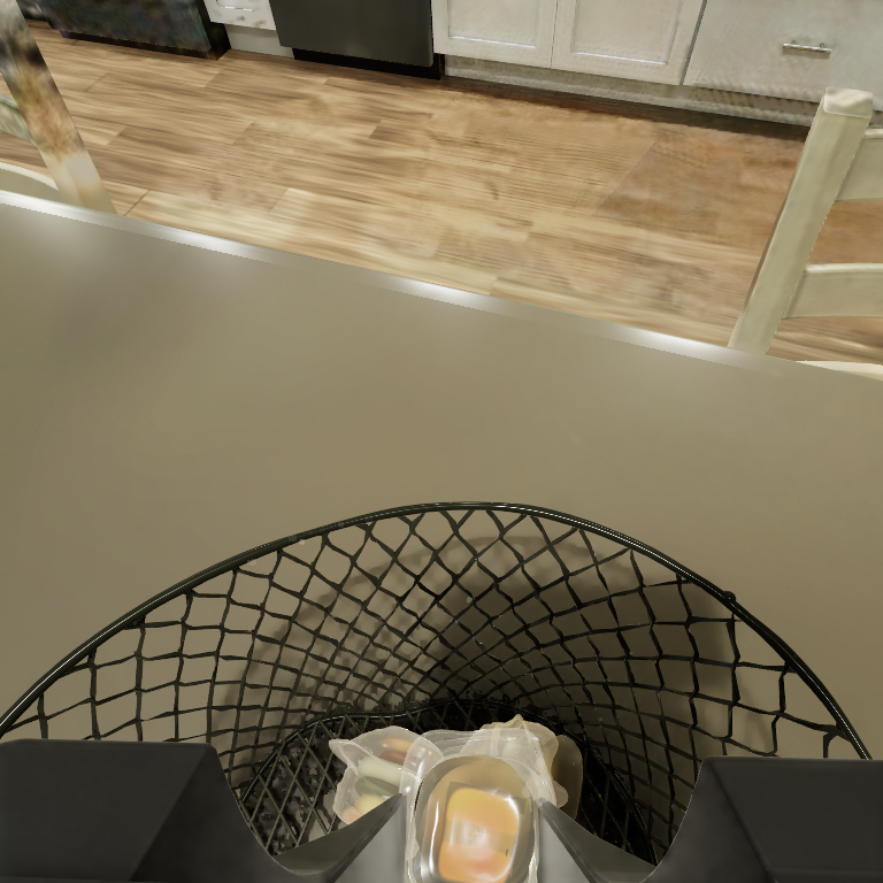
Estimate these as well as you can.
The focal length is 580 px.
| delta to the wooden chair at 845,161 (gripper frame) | right: 8.8 in, up: 6.8 in and forward: 11.9 in |
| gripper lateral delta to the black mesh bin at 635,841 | right: 2.2 in |
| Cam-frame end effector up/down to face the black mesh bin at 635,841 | down |
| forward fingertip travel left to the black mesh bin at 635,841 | 1.6 in |
